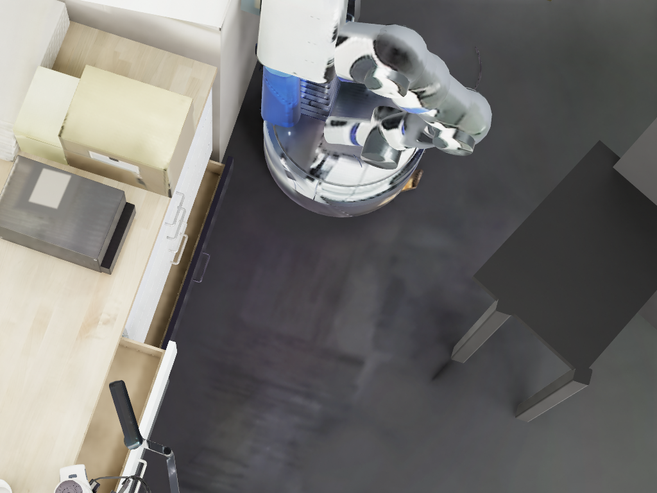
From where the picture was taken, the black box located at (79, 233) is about 3.4m away.
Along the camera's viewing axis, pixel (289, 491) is 4.3m out.
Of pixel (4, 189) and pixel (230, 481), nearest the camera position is pixel (4, 189).
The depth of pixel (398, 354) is 4.5m.
